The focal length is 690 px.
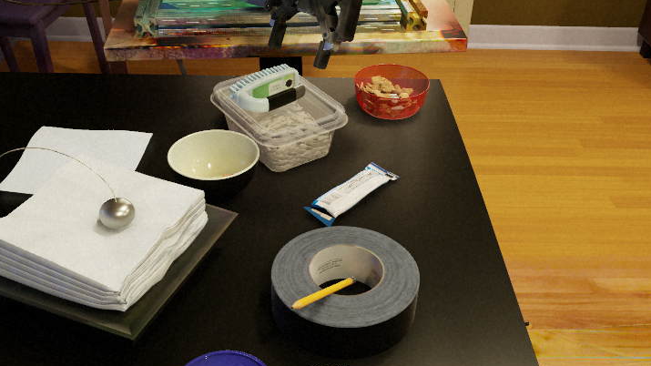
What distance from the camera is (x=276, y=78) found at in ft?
3.171

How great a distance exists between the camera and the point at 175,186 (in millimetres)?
774

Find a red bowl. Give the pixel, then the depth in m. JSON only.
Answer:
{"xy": [411, 81], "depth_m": 1.133}

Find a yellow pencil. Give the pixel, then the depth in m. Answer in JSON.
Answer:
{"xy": [330, 290], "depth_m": 0.691}

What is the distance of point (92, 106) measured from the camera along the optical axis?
1091 mm

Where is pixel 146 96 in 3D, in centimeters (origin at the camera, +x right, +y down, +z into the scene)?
(-29.1, -14.1, 112.2)

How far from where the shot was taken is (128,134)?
3.326 feet

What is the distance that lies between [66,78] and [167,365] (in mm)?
665

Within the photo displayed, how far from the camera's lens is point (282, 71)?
3.194ft

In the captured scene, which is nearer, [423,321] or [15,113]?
[423,321]

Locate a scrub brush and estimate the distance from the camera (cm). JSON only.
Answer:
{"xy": [263, 94], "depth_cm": 96.5}

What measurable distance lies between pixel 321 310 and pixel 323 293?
0.018 m

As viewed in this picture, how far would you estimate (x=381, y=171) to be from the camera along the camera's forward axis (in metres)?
0.952

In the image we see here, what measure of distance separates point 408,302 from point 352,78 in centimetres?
58.6

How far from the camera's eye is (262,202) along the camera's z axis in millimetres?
896

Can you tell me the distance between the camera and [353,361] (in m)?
0.686

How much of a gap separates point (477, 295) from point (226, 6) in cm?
75.9

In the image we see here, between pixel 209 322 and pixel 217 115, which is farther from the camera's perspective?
pixel 217 115

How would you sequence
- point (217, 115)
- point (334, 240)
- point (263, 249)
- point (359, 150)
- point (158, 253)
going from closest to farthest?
point (158, 253)
point (334, 240)
point (263, 249)
point (359, 150)
point (217, 115)

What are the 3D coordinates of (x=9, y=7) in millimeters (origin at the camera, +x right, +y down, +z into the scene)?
(-975, -541, 2139)
